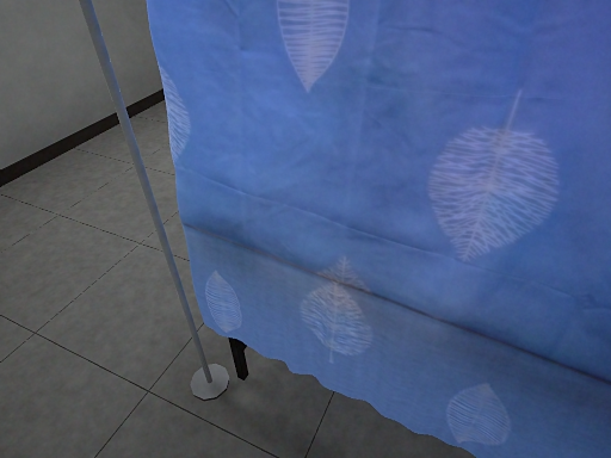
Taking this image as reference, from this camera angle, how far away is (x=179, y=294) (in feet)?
3.664

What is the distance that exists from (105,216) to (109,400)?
1.147 m

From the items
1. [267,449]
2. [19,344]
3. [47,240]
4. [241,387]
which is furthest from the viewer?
[47,240]

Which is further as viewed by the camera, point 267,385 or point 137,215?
point 137,215

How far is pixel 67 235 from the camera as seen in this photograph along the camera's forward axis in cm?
209.7

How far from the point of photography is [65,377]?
146.4cm

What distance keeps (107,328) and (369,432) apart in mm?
1100

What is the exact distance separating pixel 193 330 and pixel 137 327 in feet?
1.760

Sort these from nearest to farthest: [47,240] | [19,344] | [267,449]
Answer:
[267,449]
[19,344]
[47,240]

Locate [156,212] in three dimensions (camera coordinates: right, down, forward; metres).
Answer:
(-0.351, -0.038, 0.941)

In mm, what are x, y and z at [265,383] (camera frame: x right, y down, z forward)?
(-144, 555, 1429)

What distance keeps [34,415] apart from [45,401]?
5.2 cm

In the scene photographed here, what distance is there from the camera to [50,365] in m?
1.503

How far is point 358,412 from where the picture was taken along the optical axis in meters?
1.342

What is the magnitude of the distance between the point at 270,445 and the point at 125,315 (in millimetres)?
833

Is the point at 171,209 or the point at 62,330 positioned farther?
the point at 171,209

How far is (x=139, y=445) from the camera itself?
4.179ft

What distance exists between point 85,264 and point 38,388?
2.119 feet

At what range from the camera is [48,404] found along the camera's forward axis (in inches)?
54.50

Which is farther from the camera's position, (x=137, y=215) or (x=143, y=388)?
(x=137, y=215)

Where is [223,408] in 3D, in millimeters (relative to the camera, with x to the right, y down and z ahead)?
(-280, 615, 1361)

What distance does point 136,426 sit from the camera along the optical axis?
4.333 feet

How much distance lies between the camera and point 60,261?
1943 millimetres
